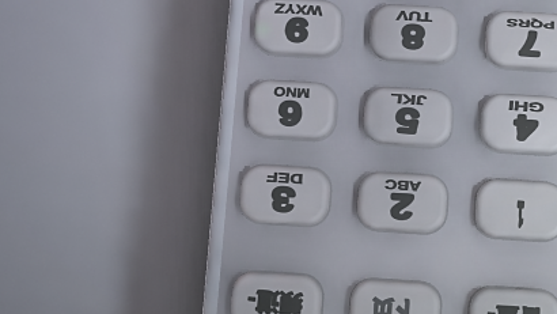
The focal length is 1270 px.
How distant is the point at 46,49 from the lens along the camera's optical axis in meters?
0.185

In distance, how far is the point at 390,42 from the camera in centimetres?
15.5

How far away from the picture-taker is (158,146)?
181 millimetres

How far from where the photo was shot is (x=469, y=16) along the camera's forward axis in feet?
0.514

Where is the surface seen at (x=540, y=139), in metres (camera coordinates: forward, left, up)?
(0.152, -0.032, 0.002)

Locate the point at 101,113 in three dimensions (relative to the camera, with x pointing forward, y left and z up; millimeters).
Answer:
(182, 25, 6)

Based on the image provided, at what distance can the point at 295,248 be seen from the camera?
0.156 metres

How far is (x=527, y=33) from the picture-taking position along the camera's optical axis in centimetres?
15.3

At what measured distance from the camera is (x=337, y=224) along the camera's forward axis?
0.156 meters

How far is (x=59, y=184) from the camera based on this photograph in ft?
0.596

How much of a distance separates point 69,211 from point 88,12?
29 millimetres
